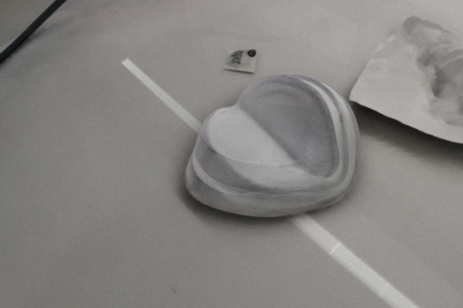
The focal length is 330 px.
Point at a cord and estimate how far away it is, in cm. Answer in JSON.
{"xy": [55, 5], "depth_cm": 27.3}
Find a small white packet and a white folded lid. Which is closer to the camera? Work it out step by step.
Small white packet: at (242, 60), depth ≈ 23.9 cm
White folded lid: at (297, 161), depth ≈ 17.8 cm
Depths: 17.8 < 23.9
Closer to the camera: white folded lid
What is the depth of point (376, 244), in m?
0.15
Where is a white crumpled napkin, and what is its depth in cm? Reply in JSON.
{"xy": [460, 73], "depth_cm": 19.6}
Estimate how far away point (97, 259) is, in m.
0.15
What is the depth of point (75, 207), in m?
0.17
